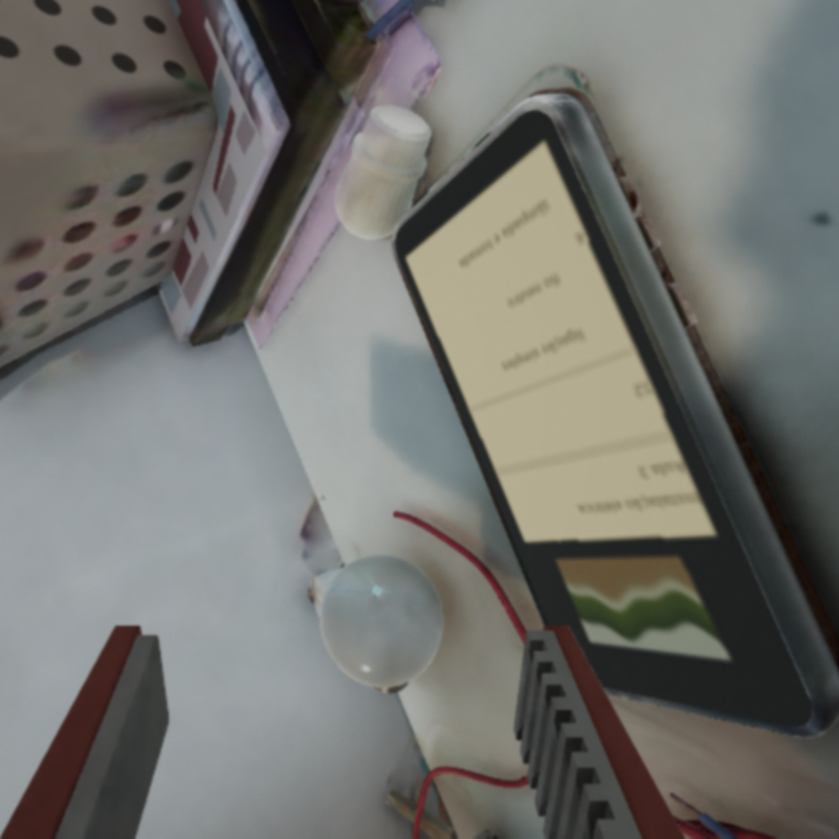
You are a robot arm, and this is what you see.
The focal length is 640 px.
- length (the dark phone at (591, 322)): 0.164m
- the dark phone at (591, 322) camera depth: 0.162m
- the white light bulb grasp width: 0.056m
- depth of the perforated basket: 0.235m
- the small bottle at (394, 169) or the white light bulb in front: the small bottle
